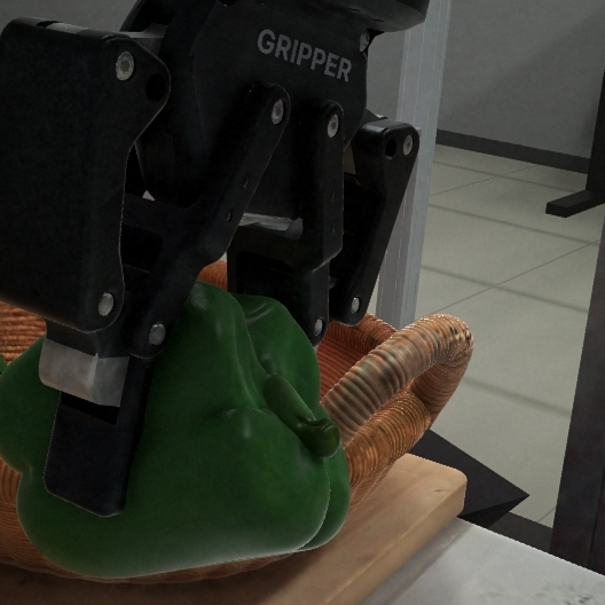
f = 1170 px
Q1. Tell which is farther away: pixel 282,265 or pixel 89,197.
A1. pixel 282,265

Q2. Tell which is farther away: pixel 470,511 or pixel 374,567.
A2. pixel 470,511

Q3. Tell which is farther away: pixel 363,128 or pixel 458,557.
A3. pixel 458,557

Q4. Give me the depth of pixel 339,156. I need it in cm. Digits only.
A4. 29.2

Q5. Say how far pixel 374,567 is from pixel 363,128. I need it in cm. Digits only.
A5. 27.2

